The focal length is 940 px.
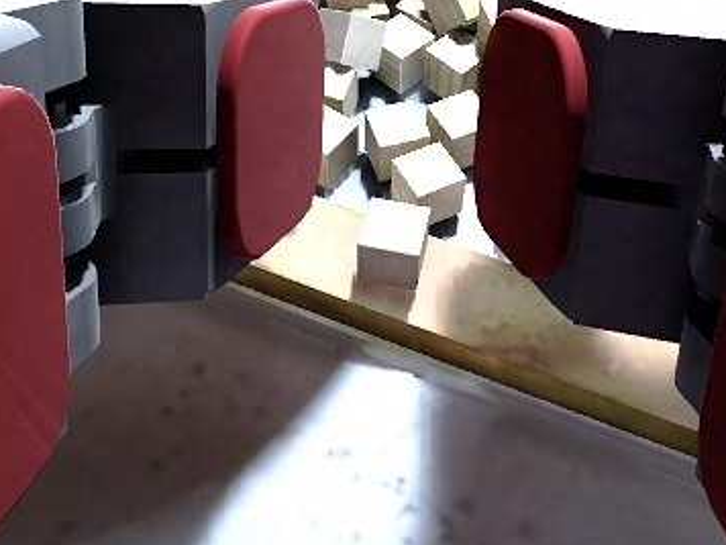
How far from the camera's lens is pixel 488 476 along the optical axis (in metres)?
0.146

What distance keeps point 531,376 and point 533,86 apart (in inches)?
2.15

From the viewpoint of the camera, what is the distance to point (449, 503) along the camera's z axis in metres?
0.144

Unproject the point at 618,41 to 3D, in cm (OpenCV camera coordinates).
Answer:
(2.7, -2.4, 9.7)

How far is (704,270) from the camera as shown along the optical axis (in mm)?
93

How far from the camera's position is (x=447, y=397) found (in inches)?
6.05

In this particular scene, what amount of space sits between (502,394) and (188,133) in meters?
0.075

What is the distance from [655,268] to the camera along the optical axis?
4.09 inches

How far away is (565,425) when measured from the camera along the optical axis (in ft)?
0.495

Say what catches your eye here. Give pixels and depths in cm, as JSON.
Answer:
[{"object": "pale wooden block", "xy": [384, 225], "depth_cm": 15.0}]

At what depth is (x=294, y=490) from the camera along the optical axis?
14.5 centimetres

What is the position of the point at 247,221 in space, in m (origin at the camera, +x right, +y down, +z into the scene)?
(-0.014, -0.006, 0.112)

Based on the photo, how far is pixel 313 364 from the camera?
15.7 cm
